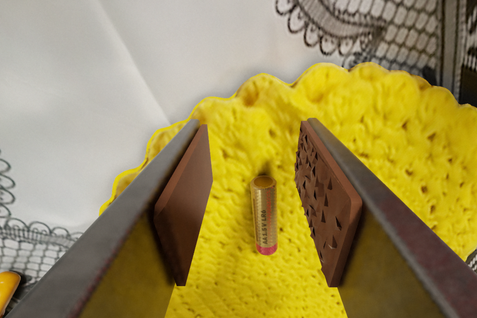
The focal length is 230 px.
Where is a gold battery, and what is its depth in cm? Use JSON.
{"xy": [267, 240], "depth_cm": 13.0}
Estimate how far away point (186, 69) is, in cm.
10.6
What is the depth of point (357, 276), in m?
0.043
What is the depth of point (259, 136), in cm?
11.3
